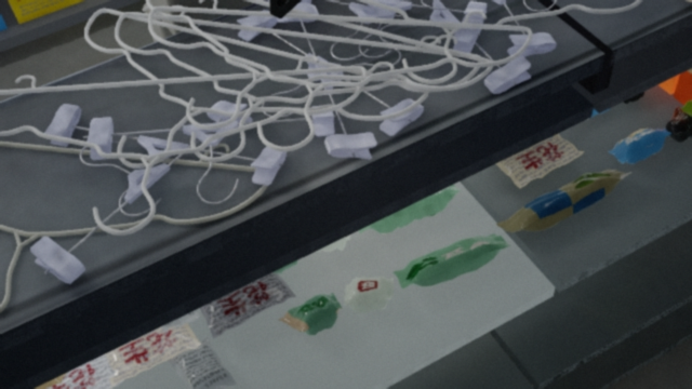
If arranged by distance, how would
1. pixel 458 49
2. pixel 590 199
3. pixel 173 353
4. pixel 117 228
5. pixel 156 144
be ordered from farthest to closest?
pixel 590 199, pixel 173 353, pixel 458 49, pixel 156 144, pixel 117 228

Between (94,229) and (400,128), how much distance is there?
329 mm

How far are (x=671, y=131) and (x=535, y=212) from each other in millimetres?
322

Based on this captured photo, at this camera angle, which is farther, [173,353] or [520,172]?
[520,172]

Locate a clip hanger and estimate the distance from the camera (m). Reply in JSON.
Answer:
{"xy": [45, 246], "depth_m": 0.782}

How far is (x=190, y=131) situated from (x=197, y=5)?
670 millimetres

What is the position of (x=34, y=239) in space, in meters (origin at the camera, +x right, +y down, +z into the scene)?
(-0.309, 0.044, 0.832)

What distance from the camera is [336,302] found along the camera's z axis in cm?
129.1

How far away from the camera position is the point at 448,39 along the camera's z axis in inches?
36.77

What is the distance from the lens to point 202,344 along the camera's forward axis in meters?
1.249

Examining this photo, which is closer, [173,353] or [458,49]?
[458,49]

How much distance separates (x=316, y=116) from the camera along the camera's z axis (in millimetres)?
877

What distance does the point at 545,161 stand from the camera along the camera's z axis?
4.708 ft

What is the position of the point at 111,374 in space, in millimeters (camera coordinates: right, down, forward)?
(-341, 262, 1222)

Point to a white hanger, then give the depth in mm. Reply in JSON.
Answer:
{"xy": [294, 147], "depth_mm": 820}

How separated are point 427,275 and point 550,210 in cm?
23.7

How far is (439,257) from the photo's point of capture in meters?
1.309

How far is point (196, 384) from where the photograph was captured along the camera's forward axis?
1192 millimetres

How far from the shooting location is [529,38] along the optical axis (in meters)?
0.919
